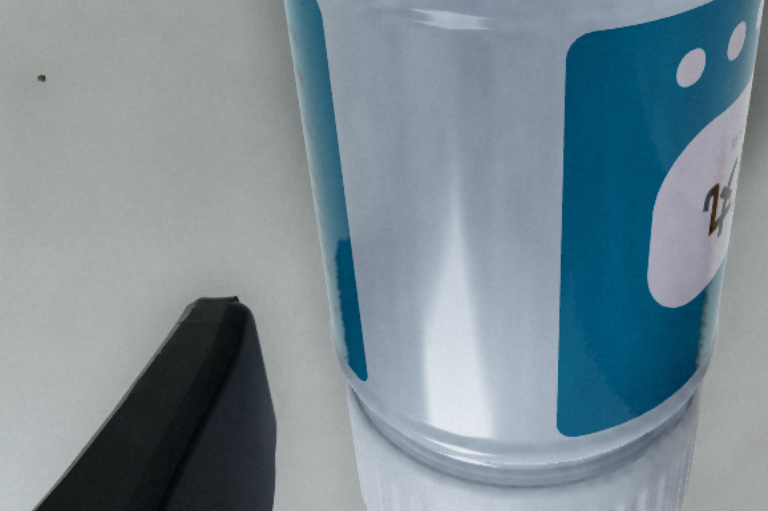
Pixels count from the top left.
> Which way must you shift to be aligned with point (748, 234): left or right?
right
> Which way must you shift to be aligned with point (735, 288): left or right?
right
> Which way must you shift to be aligned with point (136, 118): left or right?
left
> How far must you still advance to be level with point (748, 234), in cm? A rough figure will do.
about 3cm
